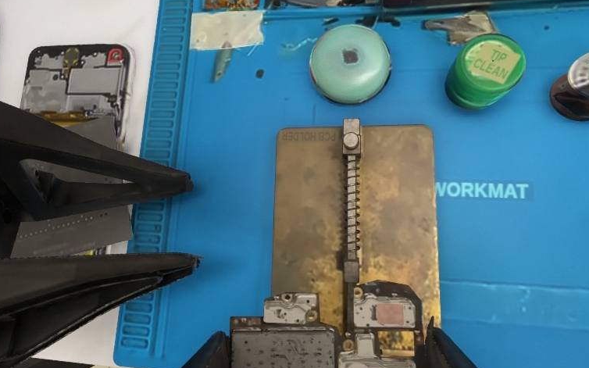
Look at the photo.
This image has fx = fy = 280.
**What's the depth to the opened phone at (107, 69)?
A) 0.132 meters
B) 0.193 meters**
B

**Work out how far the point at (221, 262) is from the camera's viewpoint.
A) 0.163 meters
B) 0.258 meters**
A

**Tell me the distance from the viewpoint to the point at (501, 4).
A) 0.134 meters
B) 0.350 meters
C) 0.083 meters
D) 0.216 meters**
A

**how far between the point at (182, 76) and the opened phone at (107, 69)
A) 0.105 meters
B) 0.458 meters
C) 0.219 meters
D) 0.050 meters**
D

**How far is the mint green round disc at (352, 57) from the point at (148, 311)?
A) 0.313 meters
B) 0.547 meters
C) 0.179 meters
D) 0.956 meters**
C

